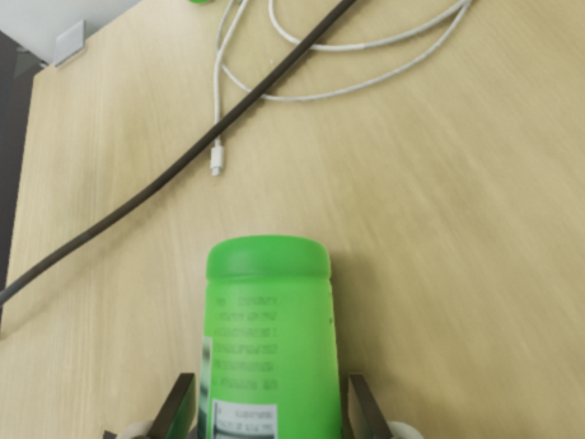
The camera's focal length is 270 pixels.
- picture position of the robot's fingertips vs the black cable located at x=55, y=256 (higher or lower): Lower.
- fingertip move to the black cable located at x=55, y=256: Left 177 millimetres / up 51 millimetres / forward 78 millimetres.
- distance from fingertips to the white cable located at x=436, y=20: 256 millimetres.
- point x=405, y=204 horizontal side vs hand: Right.
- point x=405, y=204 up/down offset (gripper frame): Up 93 millimetres.
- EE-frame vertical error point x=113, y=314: Up 4 millimetres.
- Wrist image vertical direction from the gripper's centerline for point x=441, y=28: Up.
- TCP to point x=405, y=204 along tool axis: 27 millimetres.
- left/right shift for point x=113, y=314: Left 129 millimetres.
